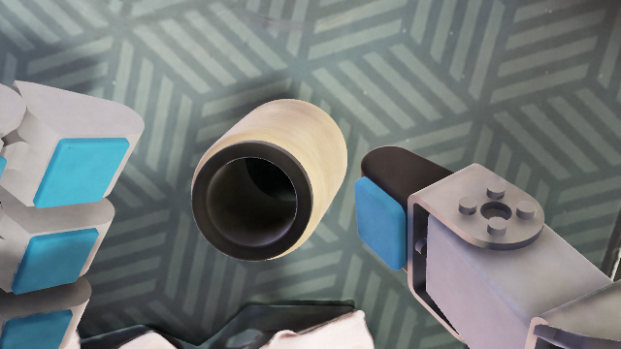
The 3D distance between the tan tube near (245, 231) and the spot at (431, 139) comes to 115 millimeters.
As far as I can tell, the spot at (431, 139) is 233 millimeters from the camera.
Looking through the camera, the tan tube near (245, 231) is about 151 millimeters away.
The camera depth at the spot at (538, 309) is 93 millimeters.
Between the spot at (433, 50) and the spot at (415, 283), the lens is nearest to the spot at (415, 283).
The photo places the spot at (303, 196) at a depth of 129 millimeters.
